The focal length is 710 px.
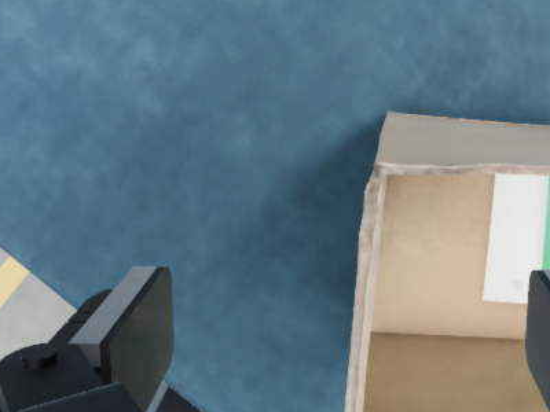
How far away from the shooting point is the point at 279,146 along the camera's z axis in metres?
0.404

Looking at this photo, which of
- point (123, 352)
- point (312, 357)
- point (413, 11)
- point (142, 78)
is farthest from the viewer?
point (312, 357)

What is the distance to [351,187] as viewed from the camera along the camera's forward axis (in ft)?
1.328

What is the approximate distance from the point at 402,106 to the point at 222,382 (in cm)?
20.0

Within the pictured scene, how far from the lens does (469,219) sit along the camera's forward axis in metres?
0.395

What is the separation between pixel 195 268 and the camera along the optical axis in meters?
0.430

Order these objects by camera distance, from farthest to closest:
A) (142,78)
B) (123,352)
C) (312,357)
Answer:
(312,357) → (142,78) → (123,352)

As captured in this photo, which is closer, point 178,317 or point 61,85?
point 61,85

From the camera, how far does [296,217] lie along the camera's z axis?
1.358ft

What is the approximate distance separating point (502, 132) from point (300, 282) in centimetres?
15.2

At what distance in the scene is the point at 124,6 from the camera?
15.47 inches

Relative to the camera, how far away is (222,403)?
17.82 inches

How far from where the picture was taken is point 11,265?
1.290m

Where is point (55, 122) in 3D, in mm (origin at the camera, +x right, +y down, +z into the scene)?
(-123, -48, 417)

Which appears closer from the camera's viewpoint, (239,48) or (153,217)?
(239,48)

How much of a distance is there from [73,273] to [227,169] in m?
0.113

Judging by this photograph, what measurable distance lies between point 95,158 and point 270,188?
0.101m

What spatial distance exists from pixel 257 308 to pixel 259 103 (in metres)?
0.122

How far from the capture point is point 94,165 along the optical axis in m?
0.421

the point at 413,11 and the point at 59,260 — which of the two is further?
the point at 59,260

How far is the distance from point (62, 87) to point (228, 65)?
0.095 meters

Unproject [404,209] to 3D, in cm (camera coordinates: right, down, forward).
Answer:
(7.3, 0.2, 39.9)

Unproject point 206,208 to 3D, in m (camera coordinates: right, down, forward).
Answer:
(-0.039, 0.001, 0.419)
